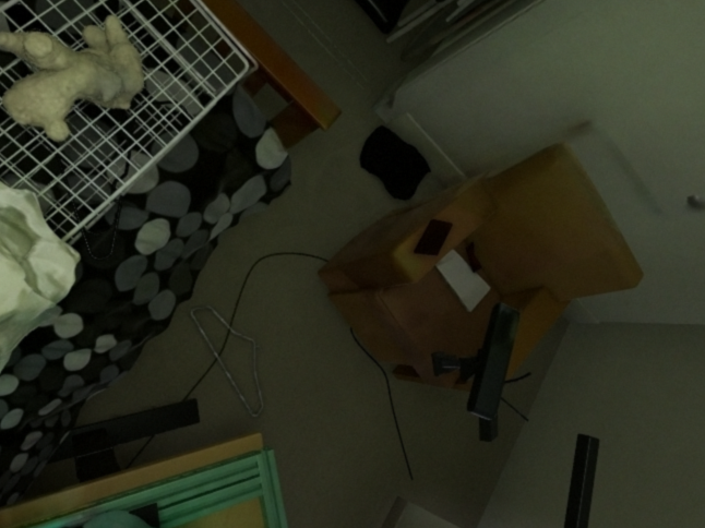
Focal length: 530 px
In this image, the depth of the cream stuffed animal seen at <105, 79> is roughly 0.6 m.
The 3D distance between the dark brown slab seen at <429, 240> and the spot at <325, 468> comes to 1.0 m.
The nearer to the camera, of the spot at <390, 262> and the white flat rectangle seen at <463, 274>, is the spot at <390, 262>.
